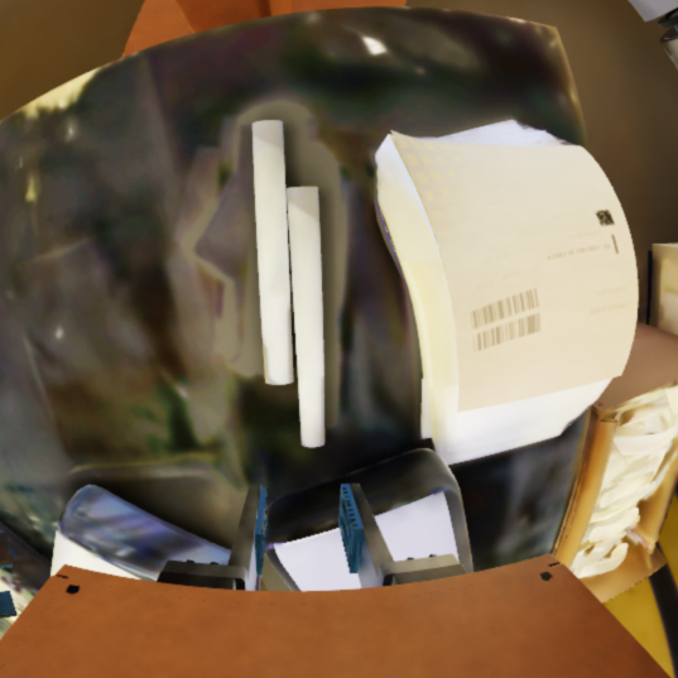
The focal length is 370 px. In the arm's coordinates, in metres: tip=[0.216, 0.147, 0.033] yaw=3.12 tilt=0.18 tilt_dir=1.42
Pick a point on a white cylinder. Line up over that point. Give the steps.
White cylinder: pixel (313, 410)
Where the gripper would land: (302, 445)
Error right in the picture ≈ 0.005 m
Error up in the picture ≈ 0.025 m
Picture right, in the arm's axes = (cos(yaw), sin(yaw)) = (cos(3.12), sin(3.12)) = (-1.000, 0.022)
Picture up, in the arm's axes = (-sin(yaw), cos(yaw)) = (-0.022, -1.000)
Move = error right * picture right + error up * picture up = 0.005 * (-1.000, 0.022) + 0.025 * (-0.022, -1.000) = (-0.006, -0.025) m
Target = tip + move = (0.216, 0.147) + (-0.006, -0.025) = (0.210, 0.122) m
Length of the move = sqrt((-0.006)^2 + (-0.025)^2) = 0.026 m
Already lined up (within 0.02 m)? 0.026 >= 0.02, so no
